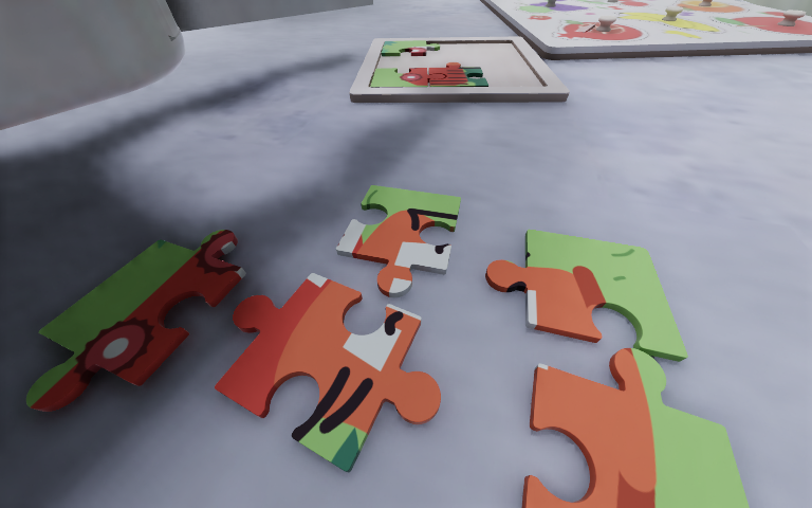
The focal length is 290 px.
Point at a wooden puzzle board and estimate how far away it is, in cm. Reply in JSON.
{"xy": [517, 62], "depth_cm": 17.4}
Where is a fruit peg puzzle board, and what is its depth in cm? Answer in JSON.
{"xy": [663, 47], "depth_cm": 17.8}
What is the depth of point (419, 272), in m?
0.073
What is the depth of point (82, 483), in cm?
4.6
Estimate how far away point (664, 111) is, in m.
0.131
